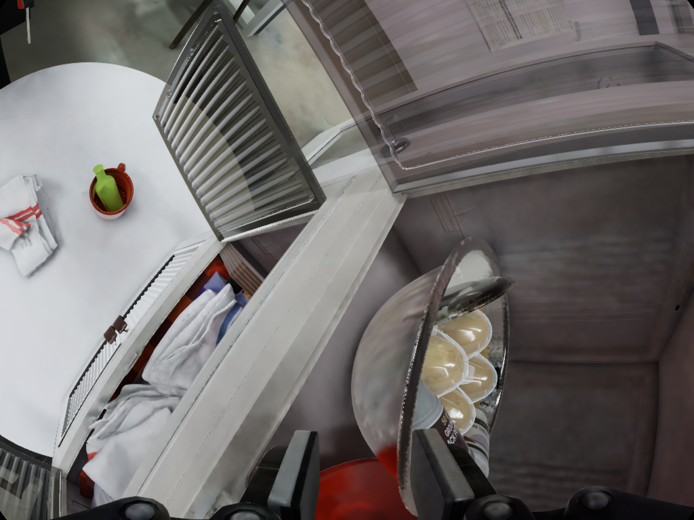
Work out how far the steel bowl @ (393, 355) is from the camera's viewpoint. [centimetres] 14.2
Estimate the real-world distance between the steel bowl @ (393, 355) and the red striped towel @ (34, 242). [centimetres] 64.6
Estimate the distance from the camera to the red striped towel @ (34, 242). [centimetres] 33.0
